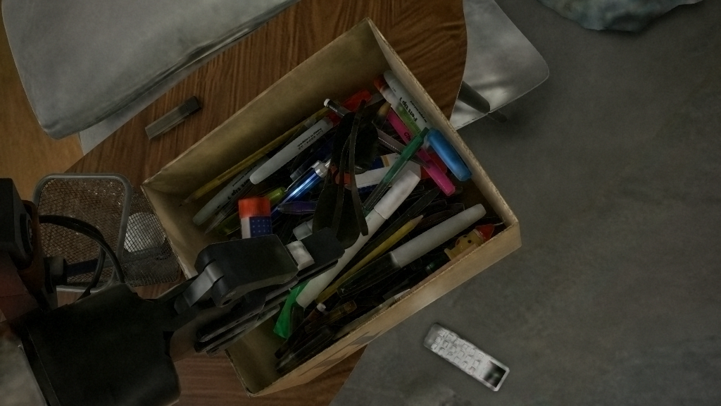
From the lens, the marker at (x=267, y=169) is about 46.5 centimetres away.
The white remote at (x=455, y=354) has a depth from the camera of 93.2 centimetres.
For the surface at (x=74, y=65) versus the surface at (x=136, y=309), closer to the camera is the surface at (x=136, y=309).
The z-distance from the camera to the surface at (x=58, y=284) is 35.8 centimetres.
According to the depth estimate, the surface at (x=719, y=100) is 90.9 centimetres from the camera.
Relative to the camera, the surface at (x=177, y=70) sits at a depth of 99.5 centimetres.
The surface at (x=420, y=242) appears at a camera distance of 45.3 centimetres.
